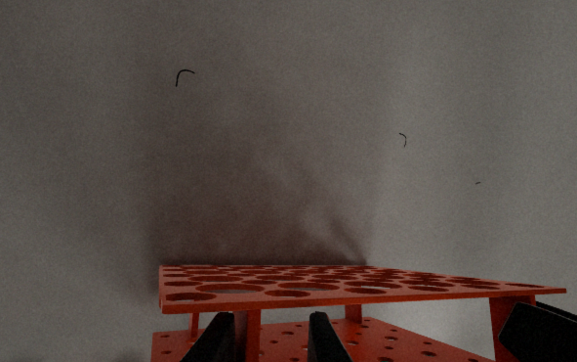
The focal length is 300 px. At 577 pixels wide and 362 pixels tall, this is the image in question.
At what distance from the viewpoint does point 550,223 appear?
416mm

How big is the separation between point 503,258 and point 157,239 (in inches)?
16.61

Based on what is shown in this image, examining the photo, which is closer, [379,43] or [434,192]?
[379,43]

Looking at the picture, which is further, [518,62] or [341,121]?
[518,62]

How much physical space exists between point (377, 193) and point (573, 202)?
0.334 meters

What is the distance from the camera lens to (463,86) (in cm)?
30.9

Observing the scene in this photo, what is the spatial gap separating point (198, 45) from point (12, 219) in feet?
0.571

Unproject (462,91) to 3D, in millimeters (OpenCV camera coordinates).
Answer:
(179, -92, 310)

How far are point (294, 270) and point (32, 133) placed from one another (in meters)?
0.200

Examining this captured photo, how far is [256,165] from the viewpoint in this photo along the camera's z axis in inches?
9.99

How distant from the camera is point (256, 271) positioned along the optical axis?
8.64 inches

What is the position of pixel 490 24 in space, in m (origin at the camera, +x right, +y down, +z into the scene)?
(0.204, -0.157, 0.303)

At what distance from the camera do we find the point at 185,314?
263mm

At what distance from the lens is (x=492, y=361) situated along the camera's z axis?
193 millimetres

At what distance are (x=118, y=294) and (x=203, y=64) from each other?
19.0 centimetres

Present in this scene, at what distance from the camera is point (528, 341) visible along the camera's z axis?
0.134m

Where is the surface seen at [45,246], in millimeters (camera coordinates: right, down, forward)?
(-172, 46, 215)

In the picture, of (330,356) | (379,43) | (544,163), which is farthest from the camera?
(544,163)

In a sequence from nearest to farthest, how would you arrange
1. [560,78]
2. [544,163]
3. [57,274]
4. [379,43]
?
1. [57,274]
2. [379,43]
3. [560,78]
4. [544,163]

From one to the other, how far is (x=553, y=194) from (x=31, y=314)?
0.577m

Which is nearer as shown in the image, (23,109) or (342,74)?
(23,109)

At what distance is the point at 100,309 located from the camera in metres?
0.238

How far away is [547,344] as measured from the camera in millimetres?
130
